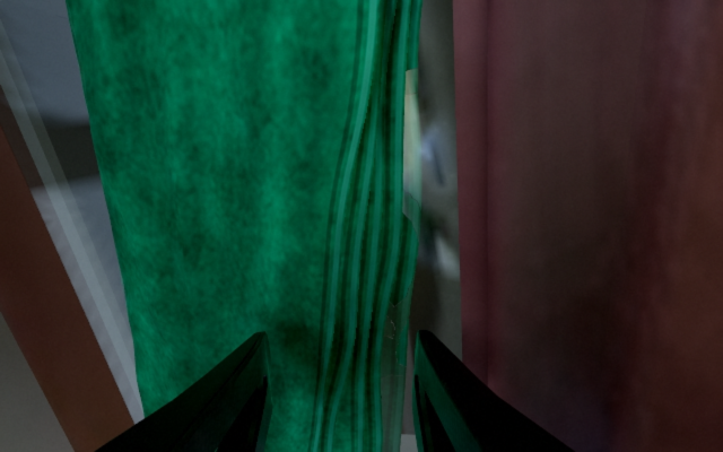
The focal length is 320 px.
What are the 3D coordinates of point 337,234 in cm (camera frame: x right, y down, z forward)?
(-0.7, 0.3, 9.5)

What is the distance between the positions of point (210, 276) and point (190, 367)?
40mm

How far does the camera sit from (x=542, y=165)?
7.0 centimetres

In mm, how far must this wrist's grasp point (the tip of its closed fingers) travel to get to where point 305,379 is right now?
28

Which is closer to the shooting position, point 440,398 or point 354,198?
point 440,398

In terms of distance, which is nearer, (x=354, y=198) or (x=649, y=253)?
(x=649, y=253)

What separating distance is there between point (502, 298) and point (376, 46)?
76 mm

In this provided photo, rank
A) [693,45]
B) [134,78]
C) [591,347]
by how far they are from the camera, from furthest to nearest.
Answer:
[134,78], [591,347], [693,45]

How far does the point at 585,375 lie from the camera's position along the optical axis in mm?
70

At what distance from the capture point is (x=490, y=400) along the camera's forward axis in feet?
0.200

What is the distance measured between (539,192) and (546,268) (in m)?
0.018

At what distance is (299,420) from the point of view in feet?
0.390

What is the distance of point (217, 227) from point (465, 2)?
9.3cm

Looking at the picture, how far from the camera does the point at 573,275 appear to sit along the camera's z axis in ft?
0.224

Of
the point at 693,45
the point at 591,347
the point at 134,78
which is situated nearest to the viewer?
the point at 693,45

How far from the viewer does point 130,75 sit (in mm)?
88

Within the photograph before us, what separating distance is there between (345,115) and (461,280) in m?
0.059

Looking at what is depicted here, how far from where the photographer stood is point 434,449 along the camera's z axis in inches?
3.07

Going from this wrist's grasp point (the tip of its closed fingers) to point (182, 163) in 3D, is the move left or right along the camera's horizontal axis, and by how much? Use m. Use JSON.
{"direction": "left", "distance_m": 0.046}

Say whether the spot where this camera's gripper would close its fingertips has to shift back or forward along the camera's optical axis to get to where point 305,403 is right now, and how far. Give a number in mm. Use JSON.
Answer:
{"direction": "forward", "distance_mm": 19}

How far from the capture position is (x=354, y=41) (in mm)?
77

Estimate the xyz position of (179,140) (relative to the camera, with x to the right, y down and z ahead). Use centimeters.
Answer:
(-5.2, -2.4, 9.1)

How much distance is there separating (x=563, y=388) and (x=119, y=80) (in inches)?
5.54

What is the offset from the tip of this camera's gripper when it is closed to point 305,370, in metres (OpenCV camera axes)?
(-0.013, 0.013, 0.016)

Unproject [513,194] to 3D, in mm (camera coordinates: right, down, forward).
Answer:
(38, -8, 80)

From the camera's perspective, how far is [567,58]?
60 millimetres

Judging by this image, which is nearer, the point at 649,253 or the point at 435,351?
the point at 649,253
